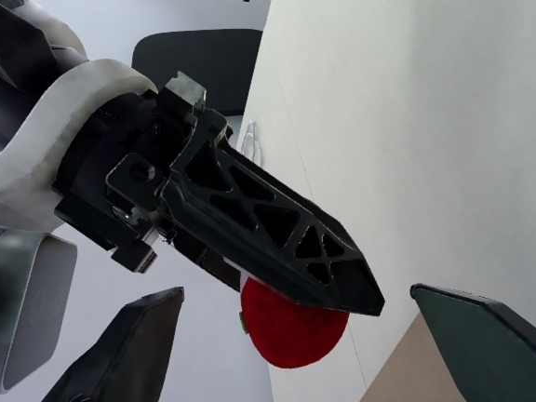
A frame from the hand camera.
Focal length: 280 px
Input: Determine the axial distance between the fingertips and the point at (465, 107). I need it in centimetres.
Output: around 10.9 centimetres
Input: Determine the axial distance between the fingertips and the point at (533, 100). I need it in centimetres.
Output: around 7.4 centimetres
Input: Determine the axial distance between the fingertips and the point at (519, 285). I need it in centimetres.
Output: around 5.4 centimetres
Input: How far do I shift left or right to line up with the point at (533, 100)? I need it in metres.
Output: right: 0.127 metres
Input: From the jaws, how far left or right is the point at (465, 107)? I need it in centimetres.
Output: right: 11.6 centimetres
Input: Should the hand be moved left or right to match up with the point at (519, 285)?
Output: right
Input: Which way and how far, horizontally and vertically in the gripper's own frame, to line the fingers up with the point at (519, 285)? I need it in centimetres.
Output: right: 12.9 centimetres / down: 2.7 centimetres
